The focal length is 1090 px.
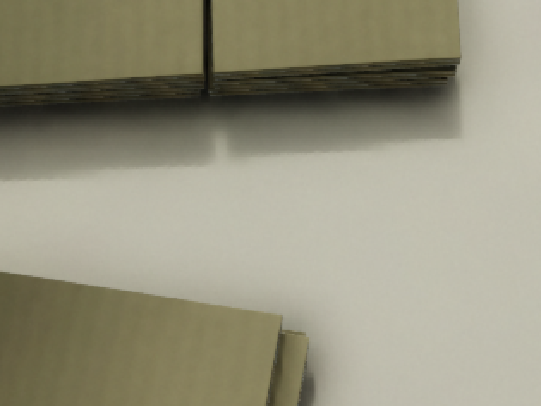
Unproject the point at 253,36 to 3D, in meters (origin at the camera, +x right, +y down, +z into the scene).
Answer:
(-0.005, -0.051, 0.338)

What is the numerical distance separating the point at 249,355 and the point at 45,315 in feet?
0.201

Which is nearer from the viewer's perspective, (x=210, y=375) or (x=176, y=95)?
(x=210, y=375)

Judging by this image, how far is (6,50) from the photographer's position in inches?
13.49

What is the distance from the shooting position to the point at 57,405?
1.033ft

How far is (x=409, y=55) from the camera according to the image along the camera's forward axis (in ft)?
1.090

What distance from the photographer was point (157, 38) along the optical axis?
0.340m

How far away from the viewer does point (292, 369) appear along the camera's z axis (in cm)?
31.9

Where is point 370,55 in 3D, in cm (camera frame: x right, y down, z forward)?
(3.0, -4.5, 33.3)

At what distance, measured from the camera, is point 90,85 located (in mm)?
342

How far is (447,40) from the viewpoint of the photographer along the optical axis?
0.333 meters

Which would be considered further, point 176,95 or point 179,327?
point 176,95

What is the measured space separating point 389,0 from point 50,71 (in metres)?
0.107

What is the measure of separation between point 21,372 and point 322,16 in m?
0.140

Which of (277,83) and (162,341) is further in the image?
(277,83)

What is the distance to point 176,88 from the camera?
0.348m
